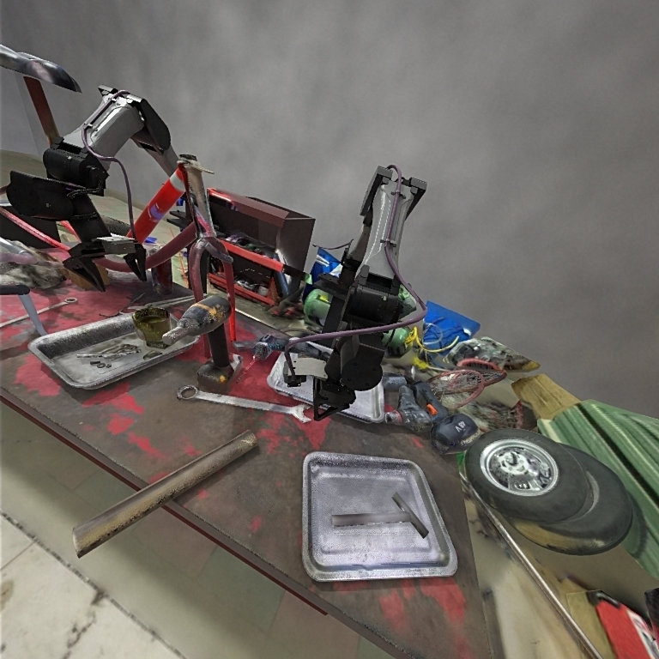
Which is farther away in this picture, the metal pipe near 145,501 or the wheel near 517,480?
The wheel.
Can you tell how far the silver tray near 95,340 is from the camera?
609 mm.
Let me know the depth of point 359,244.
625 mm.
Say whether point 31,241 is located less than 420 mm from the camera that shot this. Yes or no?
No.
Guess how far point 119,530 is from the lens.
336 mm.
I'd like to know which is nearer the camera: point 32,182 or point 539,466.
Point 32,182.
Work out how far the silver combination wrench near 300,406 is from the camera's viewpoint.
617 mm.
